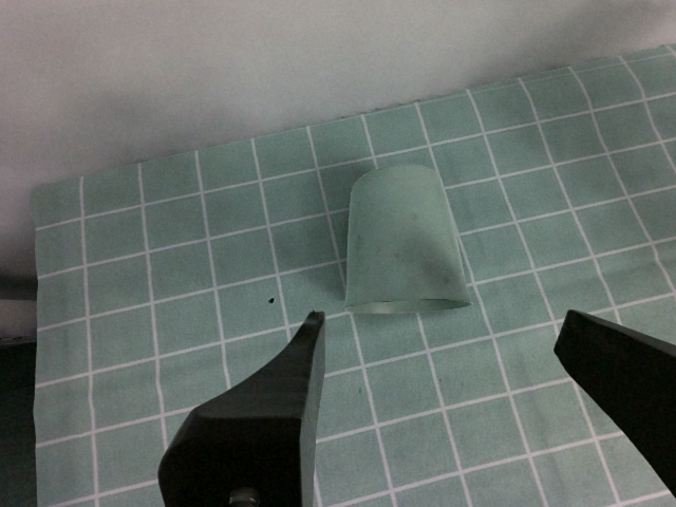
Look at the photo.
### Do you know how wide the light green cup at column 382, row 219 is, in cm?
Looks like 6.3 cm.

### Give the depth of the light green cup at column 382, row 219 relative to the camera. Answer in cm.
That's 15.7 cm.

